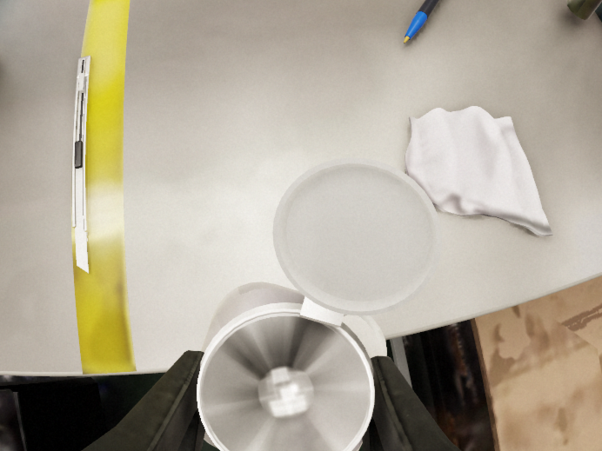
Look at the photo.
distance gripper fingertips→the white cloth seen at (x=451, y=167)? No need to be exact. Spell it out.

Twenty centimetres.

